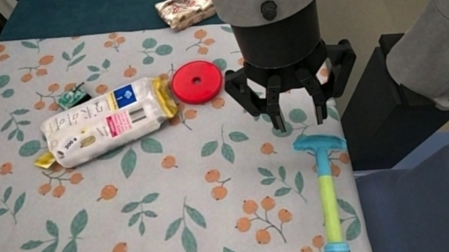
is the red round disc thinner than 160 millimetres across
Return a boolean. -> true
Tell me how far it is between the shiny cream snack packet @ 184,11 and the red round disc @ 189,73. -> 156 millimetres
